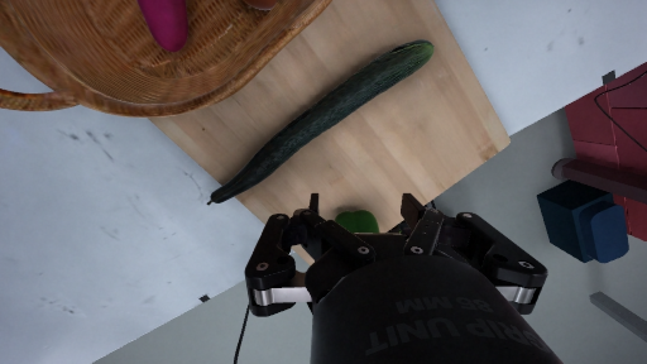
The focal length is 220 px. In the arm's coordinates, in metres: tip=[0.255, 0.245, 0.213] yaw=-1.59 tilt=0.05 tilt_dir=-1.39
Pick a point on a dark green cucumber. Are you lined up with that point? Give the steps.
Dark green cucumber: pixel (412, 53)
Going straight down, the gripper lands at: (344, 167)
Gap right in the picture ~ 0.067 m
Gap up in the picture ~ 0.136 m
Picture right, in the arm's axes = (cos(yaw), sin(yaw)) = (cos(-1.59), sin(-1.59)) = (-0.019, -1.000)
Picture up, in the arm's axes = (-sin(yaw), cos(yaw)) = (1.000, -0.019)
Move = gap right * picture right + gap up * picture up = 0.067 * (-0.019, -1.000) + 0.136 * (1.000, -0.019) = (0.135, -0.070) m
Goal = tip + move = (0.255, 0.245) + (0.135, -0.070) = (0.390, 0.175) m
Length of the move = sqrt(0.135**2 + (-0.070)**2) = 0.152 m
Lined up (within 0.02 m)? 0.152 >= 0.02, so no
